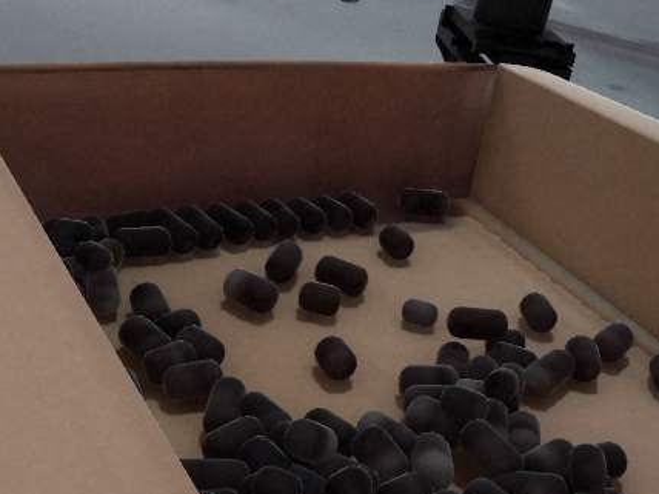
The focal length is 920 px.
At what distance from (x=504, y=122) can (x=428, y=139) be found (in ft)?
0.16

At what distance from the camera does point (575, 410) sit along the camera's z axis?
40.8 cm

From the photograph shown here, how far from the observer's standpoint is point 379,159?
55.5 centimetres

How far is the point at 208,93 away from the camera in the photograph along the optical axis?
478 mm

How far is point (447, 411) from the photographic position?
0.36 meters

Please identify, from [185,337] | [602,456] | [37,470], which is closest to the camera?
[37,470]

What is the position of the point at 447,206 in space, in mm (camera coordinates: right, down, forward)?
(72, -25, 559)

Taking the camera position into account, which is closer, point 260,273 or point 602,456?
point 602,456

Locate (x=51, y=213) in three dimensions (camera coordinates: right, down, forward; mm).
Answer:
(-141, -17, 471)

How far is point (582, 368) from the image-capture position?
0.42 meters

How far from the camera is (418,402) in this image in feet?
1.18

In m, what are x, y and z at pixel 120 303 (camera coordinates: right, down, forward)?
(-0.096, 0.026, 0.427)

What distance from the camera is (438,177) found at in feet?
1.92

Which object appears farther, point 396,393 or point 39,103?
point 39,103

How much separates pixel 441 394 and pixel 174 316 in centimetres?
11.9

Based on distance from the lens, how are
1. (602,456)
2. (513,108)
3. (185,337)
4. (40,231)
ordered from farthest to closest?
(513,108) > (185,337) > (602,456) > (40,231)

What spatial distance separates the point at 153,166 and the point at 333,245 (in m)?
0.11

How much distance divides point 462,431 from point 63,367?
0.18 metres

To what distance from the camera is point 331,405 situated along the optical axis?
1.258 feet

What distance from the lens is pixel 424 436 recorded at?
34.9cm

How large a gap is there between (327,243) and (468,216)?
0.369ft

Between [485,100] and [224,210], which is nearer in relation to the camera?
[224,210]

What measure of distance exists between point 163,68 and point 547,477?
0.27 m
